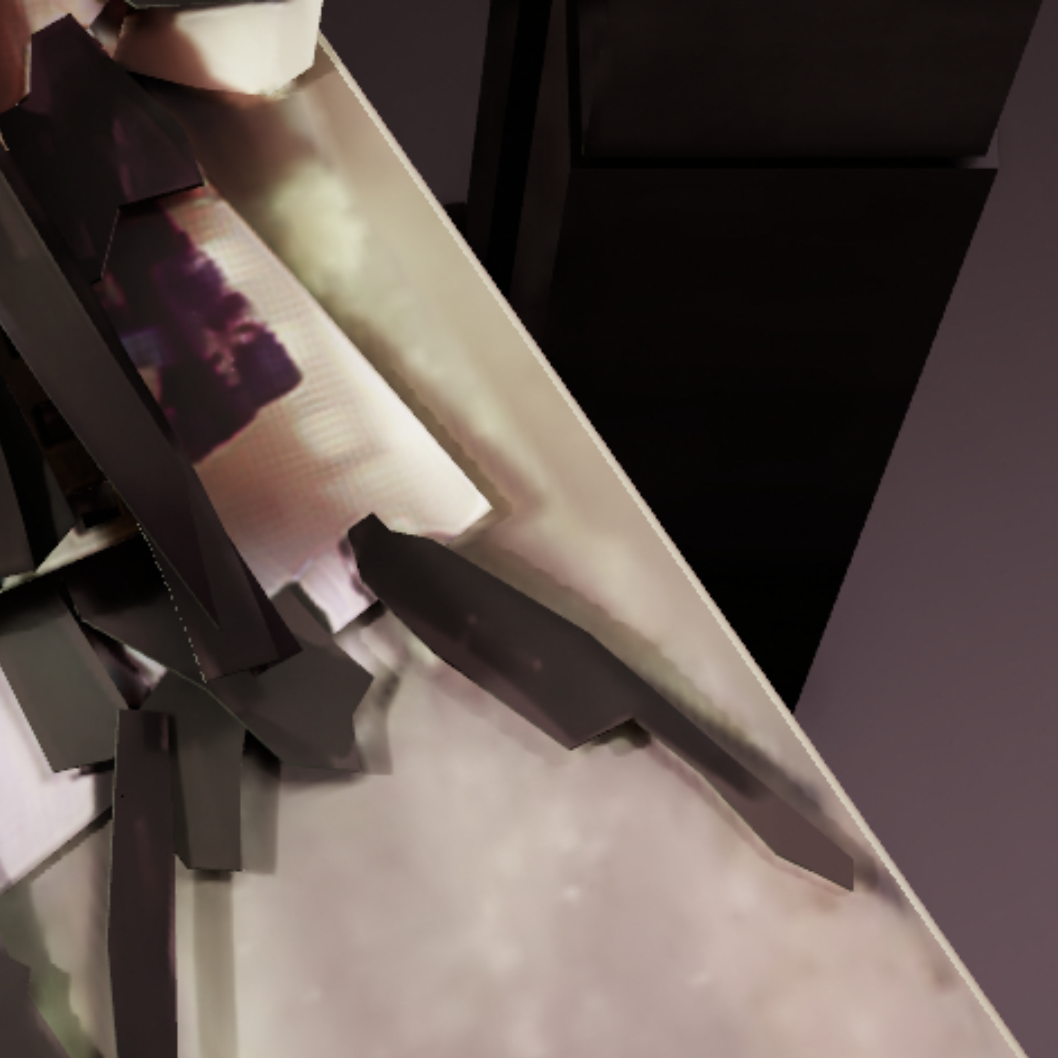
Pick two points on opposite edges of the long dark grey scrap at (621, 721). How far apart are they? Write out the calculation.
Physical span ≈ 8.1 cm
Edge pixels: (349, 527), (853, 887)
Span in pixels = sqrt((853 - 349)^2 + (887 - 527)^2) = 619 px
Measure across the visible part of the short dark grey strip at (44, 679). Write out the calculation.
Physical span ≈ 1.2 cm
Edge pixels: (13, 695), (96, 655)
Span in pixels = sqrt((96 - 13)^2 + (695 - 655)^2) = 92 px
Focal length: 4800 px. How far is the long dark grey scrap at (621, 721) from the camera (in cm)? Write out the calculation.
Depth = focal length * physical span / span in pixels = 4800 * 8.1 / 619 = 62.8 cm
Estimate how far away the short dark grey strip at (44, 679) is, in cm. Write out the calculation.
Depth = focal length * physical span / span in pixels = 4800 * 1.2 / 92 = 62.6 cm
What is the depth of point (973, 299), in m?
1.265
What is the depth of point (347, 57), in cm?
128.4
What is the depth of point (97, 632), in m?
0.632
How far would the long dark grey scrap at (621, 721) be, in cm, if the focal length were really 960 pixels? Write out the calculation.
Depth = focal length * physical span / span in pixels = 960 * 8.1 / 619 = 12.6 cm
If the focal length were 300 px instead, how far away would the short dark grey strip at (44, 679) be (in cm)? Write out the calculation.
Depth = focal length * physical span / span in pixels = 300 * 1.2 / 92 = 3.9 cm
